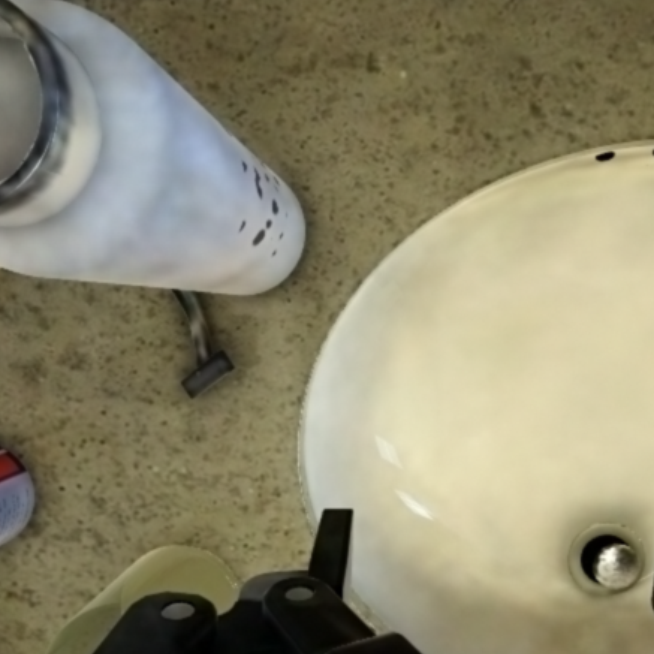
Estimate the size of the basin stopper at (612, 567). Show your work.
Real span ≈ 3.7 cm
Endpoints: (592, 567), (640, 567)
Span in the image = 640 − 592 = 48 px
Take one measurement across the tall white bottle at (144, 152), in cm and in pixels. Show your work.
Real span ≈ 6.2 cm
Endpoints: (99, 282), (171, 76)
Span in the image = √((171 − 99)² + (282 − 76)²) = 218 px
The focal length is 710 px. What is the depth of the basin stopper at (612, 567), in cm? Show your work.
Distance from the camera = focal length × real span ÷ span in the image = 710 × 3.7 ÷ 48 = 54.7 cm
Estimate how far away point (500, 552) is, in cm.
56.7
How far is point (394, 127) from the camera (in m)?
0.393
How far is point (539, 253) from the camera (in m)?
0.500
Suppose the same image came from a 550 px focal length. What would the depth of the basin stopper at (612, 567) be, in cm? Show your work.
Distance from the camera = focal length × real span ÷ span in the image = 550 × 3.7 ÷ 48 = 42.4 cm
